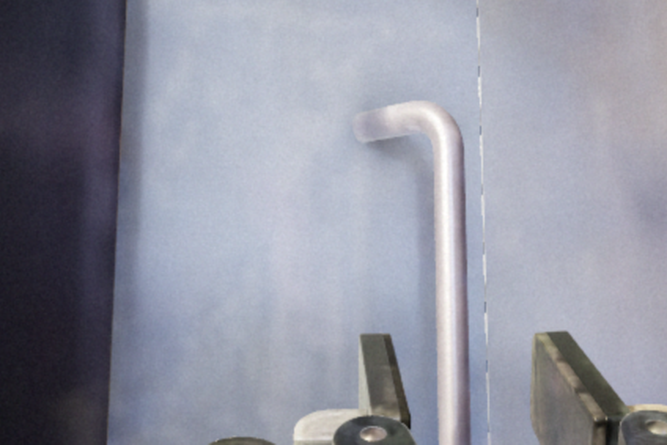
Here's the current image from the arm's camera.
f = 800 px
Question: How far do I shift left or right to line up with the spot at pixel (523, 376)?
Answer: Right 1.7 inches

Question: How far do I shift left or right to line up with the spot at pixel (494, 286)?
Answer: Right 1.2 inches

Question: How far do I shift left or right to line up with the spot at pixel (241, 202)?
Answer: Left 1.9 inches

Question: how much further does the gripper need to advance to be level with the spot at pixel (241, 202)
Answer: 1.3 inches

Question: From the wrist camera's point of view, how high or low is the spot at pixel (241, 202) relative to the gripper's aim?
Answer: Up 1.1 inches

Question: Moving forward 7 inches along where it's aimed, does the hand stay short of the spot at pixel (523, 376)? (yes/no)
Answer: No

